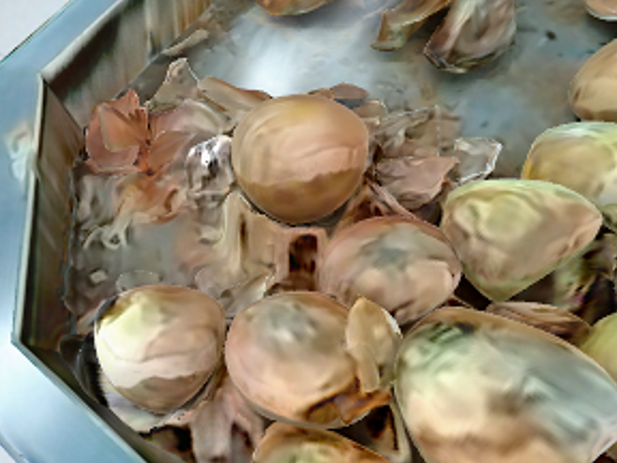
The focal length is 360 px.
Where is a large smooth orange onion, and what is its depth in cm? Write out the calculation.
Position in the image: (281, 172)
Edge pixels: (234, 134), (359, 180)
Size in the image = sqrt((359 - 234)**2 + (180 - 134)**2) = 133 px
Physical size ~ 9.0 cm
Distance from the camera = focal length * physical size / size in the image = 360 * 9.0 / 133 = 24.4 cm
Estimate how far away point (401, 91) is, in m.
0.325
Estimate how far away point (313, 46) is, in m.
0.351
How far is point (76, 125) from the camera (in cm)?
33.1
